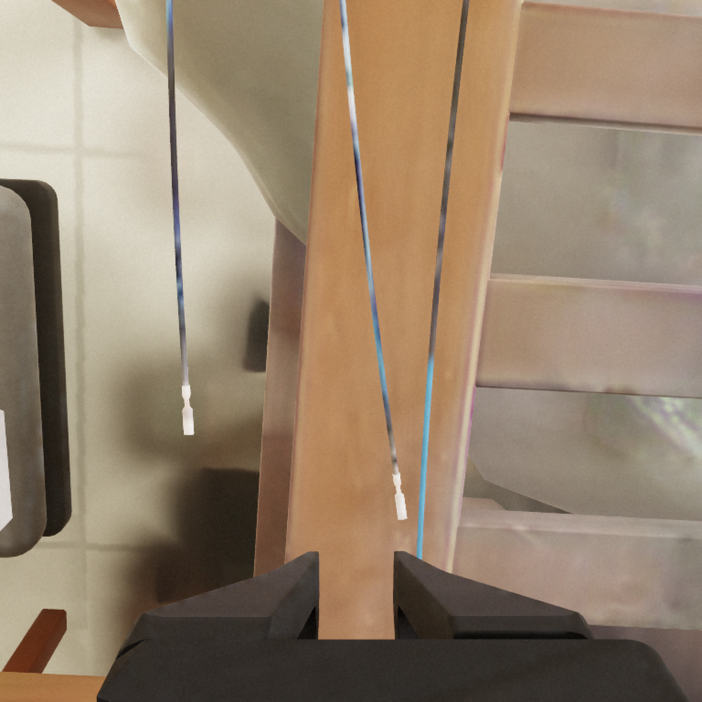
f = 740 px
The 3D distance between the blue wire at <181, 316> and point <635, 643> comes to 5.4in.
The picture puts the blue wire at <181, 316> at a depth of 7.7in.
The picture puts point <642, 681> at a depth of 3.4in.
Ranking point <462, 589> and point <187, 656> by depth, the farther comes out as point <462, 589>.
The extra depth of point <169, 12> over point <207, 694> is 3.6in.
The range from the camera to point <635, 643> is 3.7in.
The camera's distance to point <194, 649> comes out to 3.7in.
